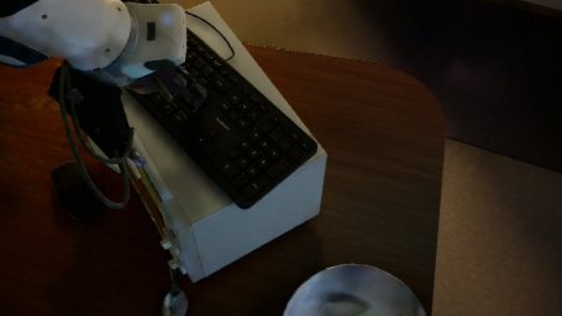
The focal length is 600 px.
> So which is further, the spot at pixel <542, 106> or the spoon at pixel <176, 314>?
The spot at pixel <542, 106>
> how far away is the spot at pixel <145, 121> from the camera in this shot
Give it in meters.
0.853 m
> Tell me which of the spot at pixel <106, 43> and the spot at pixel <520, 156> is more distant from the lens.
The spot at pixel <520, 156>
